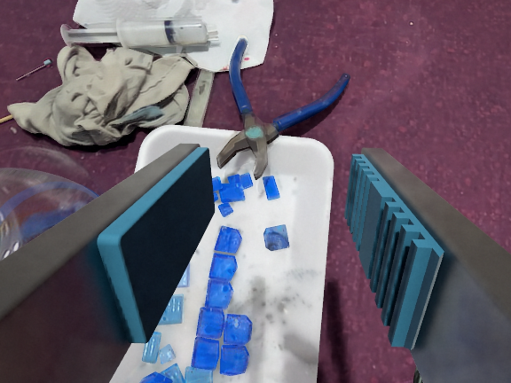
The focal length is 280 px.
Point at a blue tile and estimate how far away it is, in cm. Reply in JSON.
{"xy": [214, 294], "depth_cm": 21.4}
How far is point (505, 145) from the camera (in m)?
0.247
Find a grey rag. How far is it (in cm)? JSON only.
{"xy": [126, 81], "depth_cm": 23.4}
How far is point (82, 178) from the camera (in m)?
0.243
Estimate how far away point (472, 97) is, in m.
0.258
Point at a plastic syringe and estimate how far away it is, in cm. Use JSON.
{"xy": [153, 33], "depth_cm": 24.9}
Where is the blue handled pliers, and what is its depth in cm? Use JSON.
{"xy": [252, 126], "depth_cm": 21.9}
